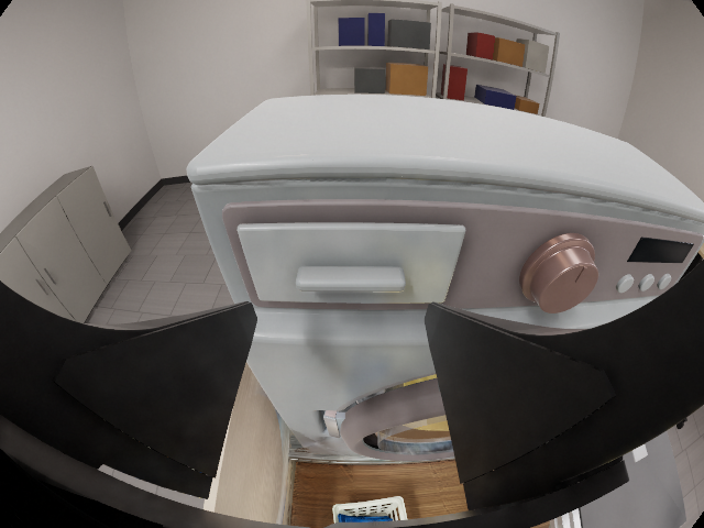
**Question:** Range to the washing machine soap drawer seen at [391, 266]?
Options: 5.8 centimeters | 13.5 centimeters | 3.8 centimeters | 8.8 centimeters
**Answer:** 13.5 centimeters

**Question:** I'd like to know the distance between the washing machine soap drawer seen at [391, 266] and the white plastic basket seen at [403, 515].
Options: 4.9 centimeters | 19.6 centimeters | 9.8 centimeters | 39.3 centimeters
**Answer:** 39.3 centimeters

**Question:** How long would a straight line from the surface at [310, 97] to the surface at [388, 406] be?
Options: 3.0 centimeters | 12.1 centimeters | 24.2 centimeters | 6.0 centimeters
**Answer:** 24.2 centimeters

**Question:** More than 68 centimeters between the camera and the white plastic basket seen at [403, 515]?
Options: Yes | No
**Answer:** No

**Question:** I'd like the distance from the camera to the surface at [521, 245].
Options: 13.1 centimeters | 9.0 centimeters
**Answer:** 13.1 centimeters

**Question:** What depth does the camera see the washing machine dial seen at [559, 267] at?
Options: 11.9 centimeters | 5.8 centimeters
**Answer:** 11.9 centimeters

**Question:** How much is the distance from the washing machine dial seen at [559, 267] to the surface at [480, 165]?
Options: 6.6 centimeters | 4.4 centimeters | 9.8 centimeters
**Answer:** 6.6 centimeters

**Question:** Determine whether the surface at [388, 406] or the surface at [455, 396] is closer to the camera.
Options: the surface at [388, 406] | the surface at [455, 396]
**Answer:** the surface at [455, 396]

